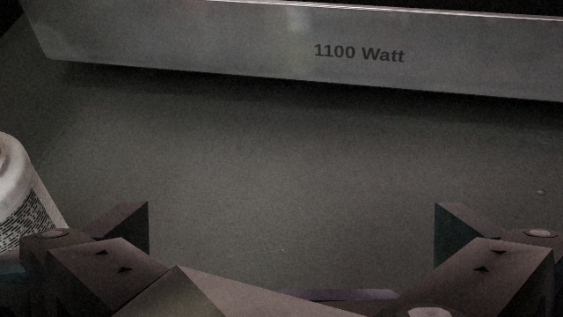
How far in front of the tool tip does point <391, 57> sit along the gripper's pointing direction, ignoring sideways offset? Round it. ~7 inches
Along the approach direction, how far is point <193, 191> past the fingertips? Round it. ~7 inches
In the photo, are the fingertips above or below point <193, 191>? below
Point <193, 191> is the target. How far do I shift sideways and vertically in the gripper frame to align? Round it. left: 2 inches; down: 1 inch
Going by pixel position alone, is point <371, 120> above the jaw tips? yes
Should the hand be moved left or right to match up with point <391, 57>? right
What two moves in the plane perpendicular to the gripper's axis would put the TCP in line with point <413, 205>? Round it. right: 3 inches; down: 1 inch
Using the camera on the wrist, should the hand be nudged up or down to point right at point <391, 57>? up
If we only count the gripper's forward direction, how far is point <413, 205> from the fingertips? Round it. ~6 inches
